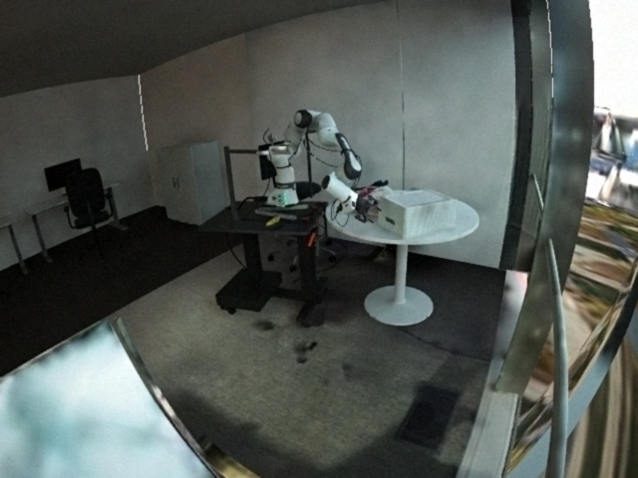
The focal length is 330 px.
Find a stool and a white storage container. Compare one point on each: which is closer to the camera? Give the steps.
Stool: pixel (270, 258), depth: about 315.8 cm
White storage container: pixel (439, 216), depth: about 170.7 cm
Depths: 170.7 < 315.8
Closer to the camera: white storage container
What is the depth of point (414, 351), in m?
1.907
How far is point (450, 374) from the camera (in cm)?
168.0
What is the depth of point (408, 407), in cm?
150.6
